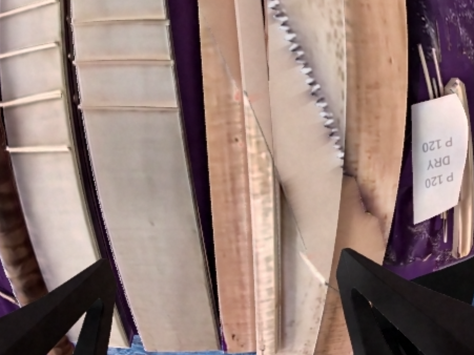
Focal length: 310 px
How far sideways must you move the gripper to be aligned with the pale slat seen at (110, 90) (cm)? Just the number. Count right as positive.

-7.5

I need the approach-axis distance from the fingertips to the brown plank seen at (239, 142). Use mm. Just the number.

116

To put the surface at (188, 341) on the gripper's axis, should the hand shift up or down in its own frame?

down

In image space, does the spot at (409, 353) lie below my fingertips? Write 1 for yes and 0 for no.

1

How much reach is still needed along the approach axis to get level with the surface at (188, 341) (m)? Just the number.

0.078

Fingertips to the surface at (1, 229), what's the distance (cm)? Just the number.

20.5

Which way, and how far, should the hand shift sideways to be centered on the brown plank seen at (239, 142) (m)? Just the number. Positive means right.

0.012

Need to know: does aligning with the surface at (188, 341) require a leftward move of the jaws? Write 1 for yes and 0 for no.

1

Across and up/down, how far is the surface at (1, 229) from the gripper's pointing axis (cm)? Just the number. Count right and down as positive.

[-17.9, 5.7]

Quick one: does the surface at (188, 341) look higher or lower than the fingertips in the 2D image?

lower

